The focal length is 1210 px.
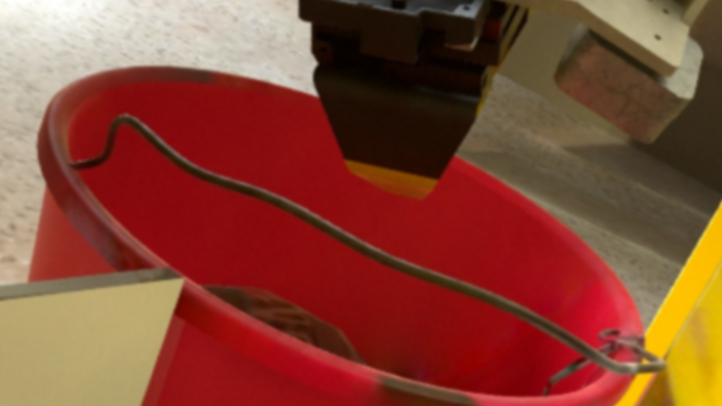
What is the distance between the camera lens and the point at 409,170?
17.25 inches

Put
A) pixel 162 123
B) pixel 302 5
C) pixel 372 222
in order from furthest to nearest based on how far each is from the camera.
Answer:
pixel 372 222, pixel 162 123, pixel 302 5

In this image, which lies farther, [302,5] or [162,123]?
[162,123]

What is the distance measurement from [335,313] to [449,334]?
0.066m

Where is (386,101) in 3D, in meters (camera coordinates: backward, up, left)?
(-0.423, 0.035, -0.009)

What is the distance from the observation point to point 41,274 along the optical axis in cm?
46.7

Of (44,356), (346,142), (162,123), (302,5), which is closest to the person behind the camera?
(44,356)

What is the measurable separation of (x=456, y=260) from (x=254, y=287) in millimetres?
112

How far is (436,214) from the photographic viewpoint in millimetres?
636

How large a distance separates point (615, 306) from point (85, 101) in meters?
0.249

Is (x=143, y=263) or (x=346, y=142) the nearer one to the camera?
(x=143, y=263)

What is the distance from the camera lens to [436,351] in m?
0.636

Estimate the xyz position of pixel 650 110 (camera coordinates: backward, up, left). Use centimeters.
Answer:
(-40.3, 3.1, -9.6)

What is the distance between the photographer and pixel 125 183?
58.2 cm

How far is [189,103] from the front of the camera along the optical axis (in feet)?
1.947

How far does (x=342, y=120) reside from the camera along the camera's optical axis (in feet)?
1.425

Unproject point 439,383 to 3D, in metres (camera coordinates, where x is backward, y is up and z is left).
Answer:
(-0.632, -0.094, -0.041)

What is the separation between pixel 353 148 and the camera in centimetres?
44.1

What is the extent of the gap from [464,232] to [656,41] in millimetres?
246

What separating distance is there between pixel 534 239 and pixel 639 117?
20.5 centimetres

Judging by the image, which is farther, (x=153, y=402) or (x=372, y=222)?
(x=372, y=222)

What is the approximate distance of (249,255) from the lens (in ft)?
2.125

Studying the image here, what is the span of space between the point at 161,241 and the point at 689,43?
0.301 meters
